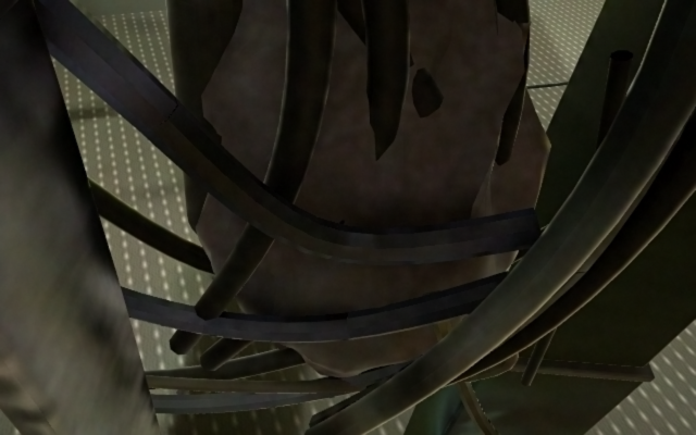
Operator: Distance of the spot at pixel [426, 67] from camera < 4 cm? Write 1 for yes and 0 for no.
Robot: 0
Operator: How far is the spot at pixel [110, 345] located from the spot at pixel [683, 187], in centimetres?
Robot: 8.8
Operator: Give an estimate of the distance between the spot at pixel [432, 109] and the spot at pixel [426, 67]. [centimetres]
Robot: 0.7
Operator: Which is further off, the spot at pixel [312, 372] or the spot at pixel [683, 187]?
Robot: spot at pixel [312, 372]
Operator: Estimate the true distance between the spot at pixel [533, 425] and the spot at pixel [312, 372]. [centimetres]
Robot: 48.2
